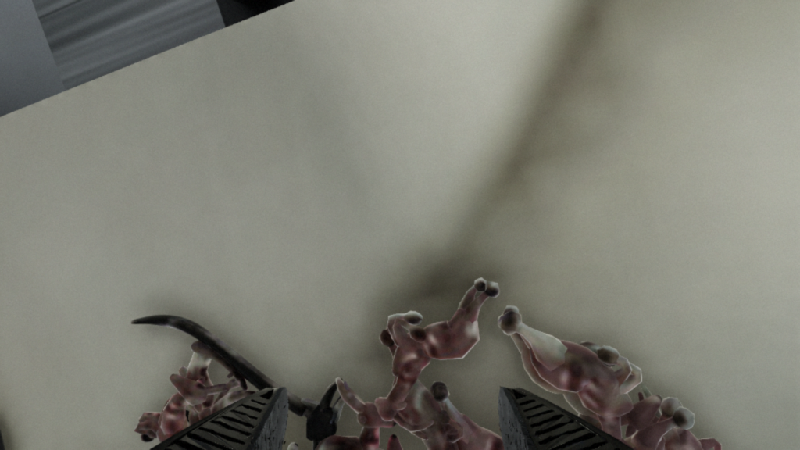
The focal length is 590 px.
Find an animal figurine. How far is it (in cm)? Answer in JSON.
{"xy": [404, 367], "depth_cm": 18.6}
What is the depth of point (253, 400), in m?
0.147
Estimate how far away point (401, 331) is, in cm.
18.6
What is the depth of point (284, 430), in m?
0.156
